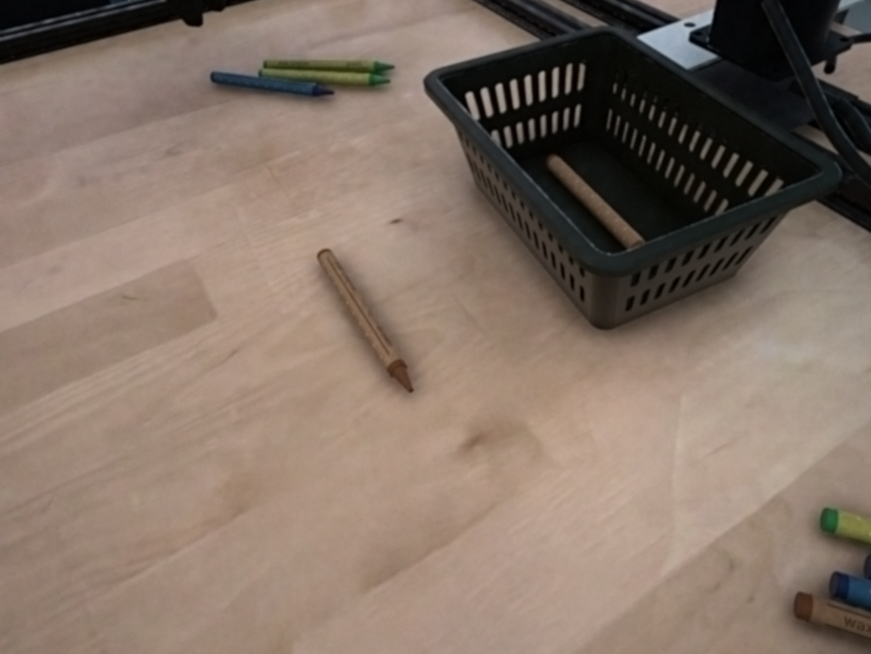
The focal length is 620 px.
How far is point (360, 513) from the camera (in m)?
0.209
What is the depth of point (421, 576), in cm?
19.4
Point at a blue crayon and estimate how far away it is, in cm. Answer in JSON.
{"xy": [275, 83], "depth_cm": 40.5}
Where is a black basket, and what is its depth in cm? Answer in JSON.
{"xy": [537, 196], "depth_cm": 22.9}
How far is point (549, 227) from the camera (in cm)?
22.0
